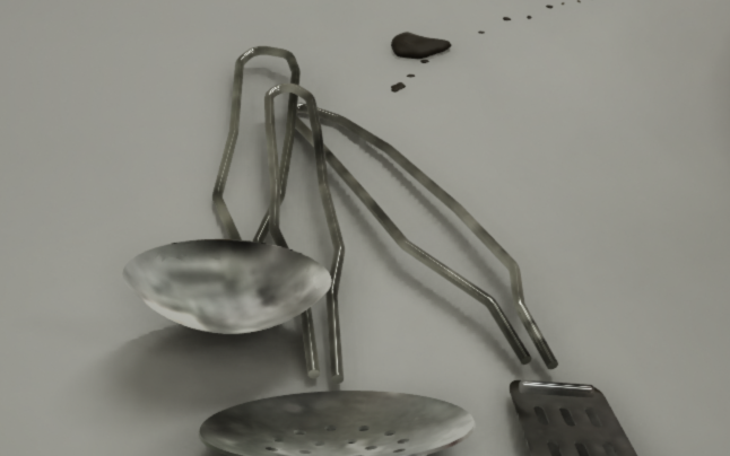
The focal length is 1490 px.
please estimate depth for the surface at (521, 314)
Answer: approx. 28.7 centimeters
Find the depth of the surface at (574, 408).
Answer: approx. 26.7 centimeters
Work out how far the steel ladle at pixel (288, 287) is from the surface at (721, 78).
Answer: approx. 16.4 centimeters
Between the steel skimmer at pixel (316, 415) and the surface at (687, 148), which is further from where the shot was taken?
Answer: the surface at (687, 148)
Depth reading at the steel ladle at pixel (288, 287)?
Answer: approx. 26.8 centimeters
The surface at (465, 229) or the surface at (632, 68): which one is farther away from the camera?
Answer: the surface at (632, 68)
What's the camera depth reading for the surface at (26, 354)?
Answer: approx. 28.5 centimeters
